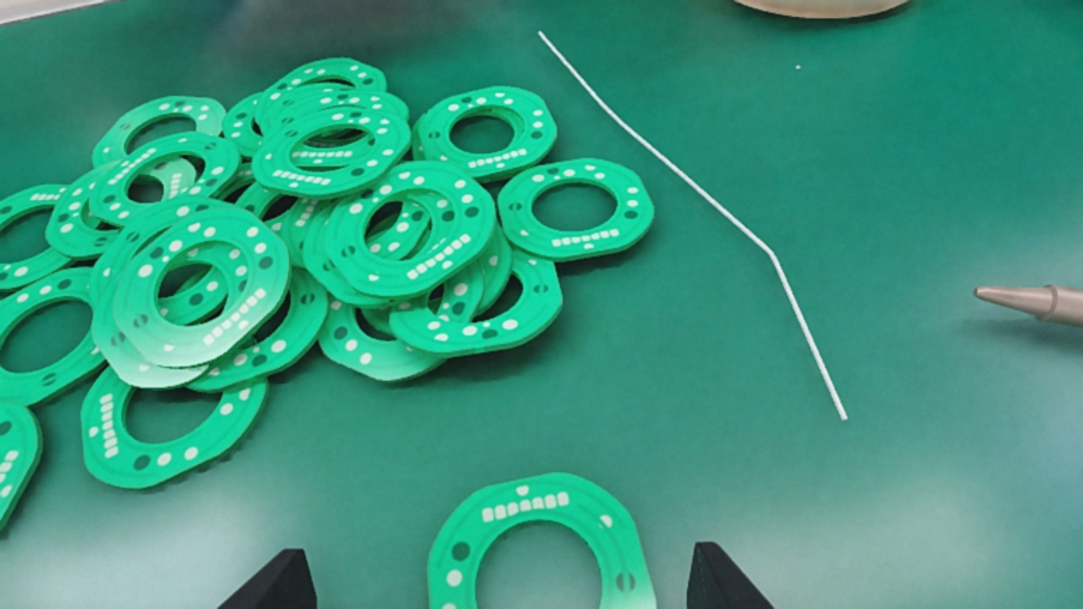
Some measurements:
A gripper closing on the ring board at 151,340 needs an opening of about 1.6 inches.
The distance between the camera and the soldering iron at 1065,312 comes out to 5.0 inches.
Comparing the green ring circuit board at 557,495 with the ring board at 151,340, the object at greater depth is the ring board.
